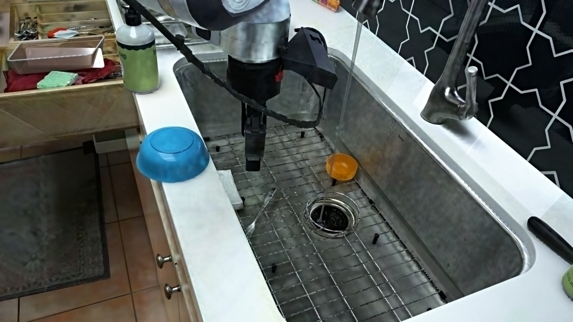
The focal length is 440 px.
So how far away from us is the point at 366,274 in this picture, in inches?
That's 33.7in.

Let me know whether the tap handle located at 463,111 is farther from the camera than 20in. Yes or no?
Yes

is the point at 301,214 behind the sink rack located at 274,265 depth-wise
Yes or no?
Yes

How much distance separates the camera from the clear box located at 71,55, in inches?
About 44.3in from the camera.

